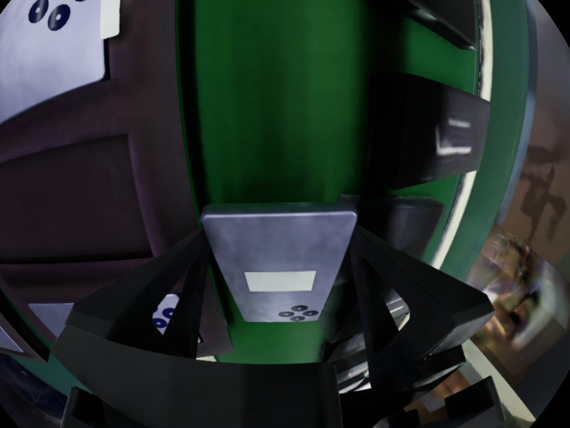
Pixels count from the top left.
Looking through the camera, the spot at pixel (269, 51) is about twelve centimetres away.
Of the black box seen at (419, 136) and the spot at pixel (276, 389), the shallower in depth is the spot at pixel (276, 389).
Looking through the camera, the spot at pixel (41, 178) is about eight centimetres away.
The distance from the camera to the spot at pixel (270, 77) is thirteen centimetres.
